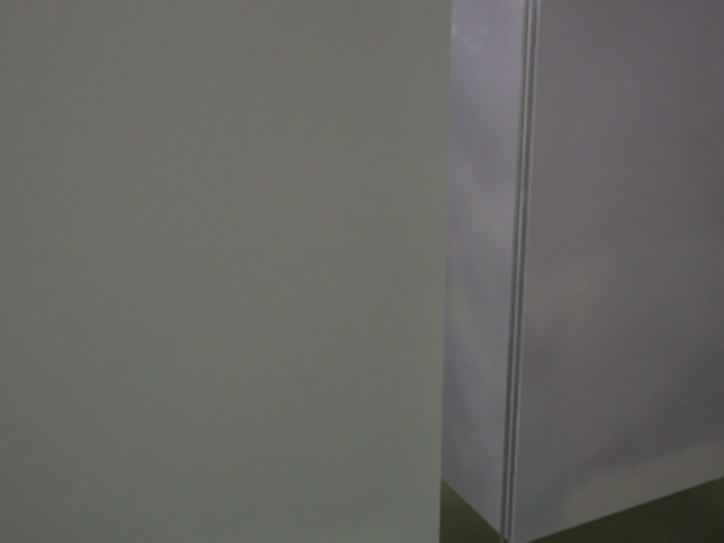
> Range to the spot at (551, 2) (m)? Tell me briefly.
Somewhere near 1.3 meters.
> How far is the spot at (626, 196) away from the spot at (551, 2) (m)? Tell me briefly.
Straight line: 0.3 meters.
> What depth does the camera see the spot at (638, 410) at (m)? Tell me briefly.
Looks like 1.6 meters.
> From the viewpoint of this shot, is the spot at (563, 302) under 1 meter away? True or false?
False.
